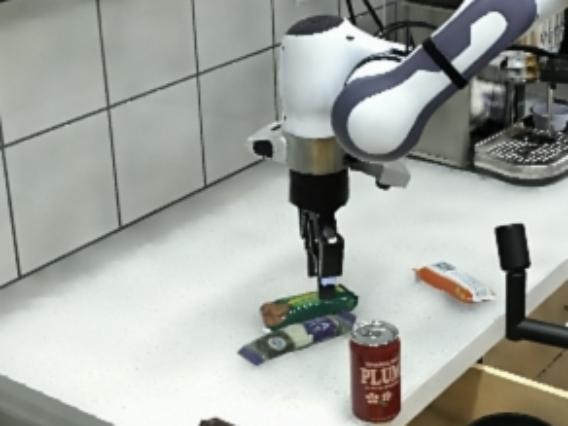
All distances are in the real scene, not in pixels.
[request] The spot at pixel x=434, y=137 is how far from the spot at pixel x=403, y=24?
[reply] Straight line: 0.54 m.
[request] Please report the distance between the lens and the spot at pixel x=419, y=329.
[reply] The camera is 1.52 m from the spot at pixel x=419, y=329.
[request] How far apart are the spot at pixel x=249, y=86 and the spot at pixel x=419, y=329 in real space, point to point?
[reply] Estimated: 0.67 m.
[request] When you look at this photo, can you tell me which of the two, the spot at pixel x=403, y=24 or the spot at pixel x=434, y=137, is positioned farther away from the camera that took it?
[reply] I'd go with the spot at pixel x=434, y=137.
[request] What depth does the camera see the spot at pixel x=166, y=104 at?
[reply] The spot at pixel x=166, y=104 sits about 1.87 m away.
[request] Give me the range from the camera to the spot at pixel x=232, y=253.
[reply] Approximately 1.75 m.
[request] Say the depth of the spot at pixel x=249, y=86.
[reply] Roughly 2.03 m.
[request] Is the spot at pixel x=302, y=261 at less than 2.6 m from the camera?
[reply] Yes
